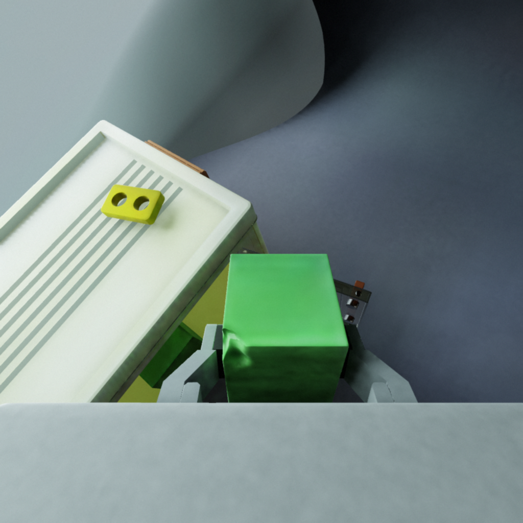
Compute the lateral displacement of the yellow block from the center of the fingertips. Answer: left 9.1 cm
i need the depth for the yellow block Answer: 24.0 cm
